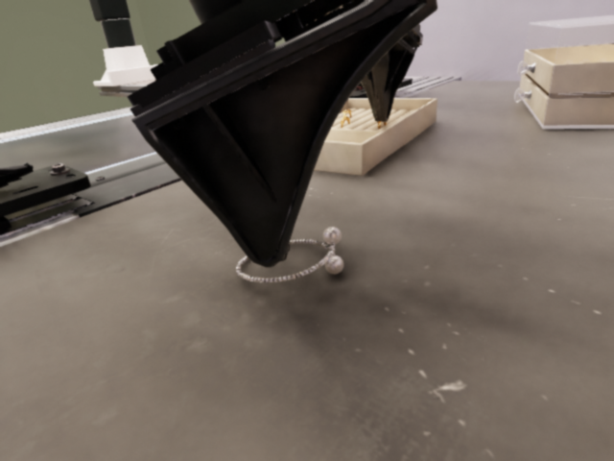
Q: What depth does the camera see the silver bracelet @ (x=331, y=264) at?
A: approx. 21.1cm
Q: What depth does the camera see the surface at (x=555, y=154) at?
A: approx. 36.2cm
Q: What depth does the camera see the surface at (x=260, y=393) at?
A: approx. 14.9cm
